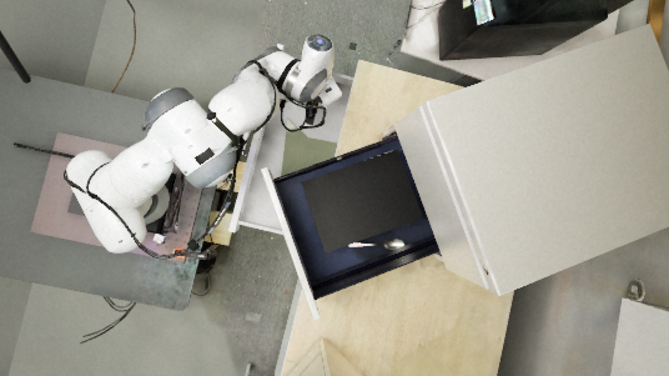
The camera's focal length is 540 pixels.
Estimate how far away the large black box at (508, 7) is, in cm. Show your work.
Real span ≈ 52.2 cm
Edge pixels: (438, 11), (607, 2)
Apparent span = √((607 − 438)² + (11 − 2)²) = 169 px
Distance = focal length × real span / apparent span = 540 × 52.2 / 169 = 166.8 cm
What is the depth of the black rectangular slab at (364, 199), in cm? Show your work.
Real span ≈ 28.9 cm
Edge pixels: (313, 217), (410, 183)
Apparent span = √((410 − 313)² + (217 − 183)²) = 103 px
Distance = focal length × real span / apparent span = 540 × 28.9 / 103 = 151.5 cm
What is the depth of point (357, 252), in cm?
156.8
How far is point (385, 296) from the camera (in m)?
1.62
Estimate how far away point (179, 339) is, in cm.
239.5
